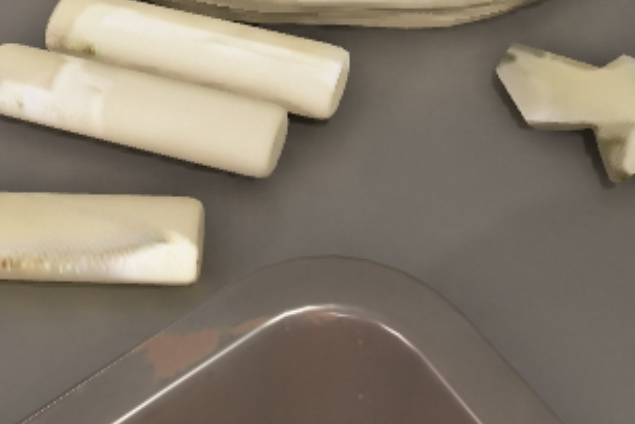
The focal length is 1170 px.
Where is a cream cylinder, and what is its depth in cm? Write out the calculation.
Location: (94, 245)
Endpoints: (50, 280), (53, 192)
Size in pixels = √((53 − 50)² + (280 − 192)²) = 88 px
True size ≈ 2.1 cm
Depth = focal length × true size ÷ size in pixels = 1170 × 2.1 ÷ 88 = 27.9 cm
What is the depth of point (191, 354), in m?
0.22
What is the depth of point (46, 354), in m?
0.27
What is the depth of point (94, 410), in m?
0.21
